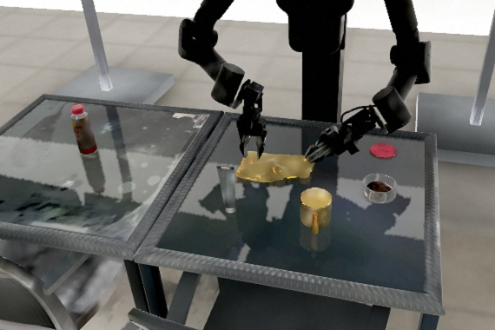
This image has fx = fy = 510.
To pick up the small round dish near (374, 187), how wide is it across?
roughly 0.11 m
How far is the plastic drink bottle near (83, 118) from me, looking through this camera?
roughly 1.75 m
